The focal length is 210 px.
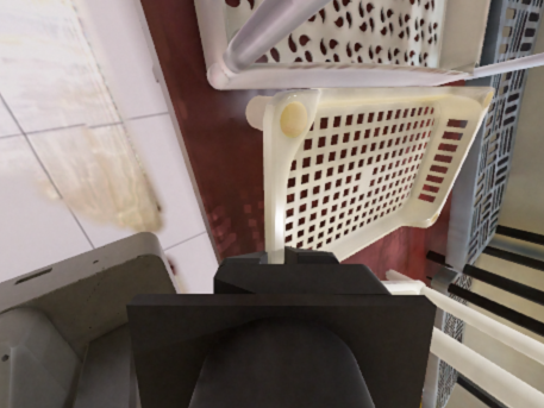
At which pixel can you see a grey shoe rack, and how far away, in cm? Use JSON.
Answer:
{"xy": [466, 237], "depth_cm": 38.1}

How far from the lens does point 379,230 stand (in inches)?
11.45

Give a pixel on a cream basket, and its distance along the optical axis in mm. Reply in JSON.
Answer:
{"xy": [299, 111], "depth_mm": 108}

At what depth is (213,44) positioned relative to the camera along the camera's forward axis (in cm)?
12.2

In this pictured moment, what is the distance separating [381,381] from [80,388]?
71.8 centimetres

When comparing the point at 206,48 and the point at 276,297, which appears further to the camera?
the point at 206,48

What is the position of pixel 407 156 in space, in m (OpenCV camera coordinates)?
(0.175, -0.062, 0.264)

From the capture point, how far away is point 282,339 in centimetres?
6.2

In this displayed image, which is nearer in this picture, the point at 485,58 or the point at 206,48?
the point at 206,48

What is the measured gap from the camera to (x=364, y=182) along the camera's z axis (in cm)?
23.6

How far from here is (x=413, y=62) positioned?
0.882ft

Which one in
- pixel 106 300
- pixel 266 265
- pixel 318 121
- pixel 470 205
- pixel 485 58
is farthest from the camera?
pixel 106 300

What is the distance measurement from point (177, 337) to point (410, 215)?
343 millimetres

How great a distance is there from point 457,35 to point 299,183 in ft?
1.094

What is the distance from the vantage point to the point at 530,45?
0.351m

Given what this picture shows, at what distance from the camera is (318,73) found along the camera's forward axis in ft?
0.511

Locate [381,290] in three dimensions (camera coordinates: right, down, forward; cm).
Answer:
(4.0, 3.1, 7.7)

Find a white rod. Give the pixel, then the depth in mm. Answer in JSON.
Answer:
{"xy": [495, 381], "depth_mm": 148}

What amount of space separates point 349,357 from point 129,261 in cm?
68.9

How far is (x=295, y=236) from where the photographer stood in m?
0.209
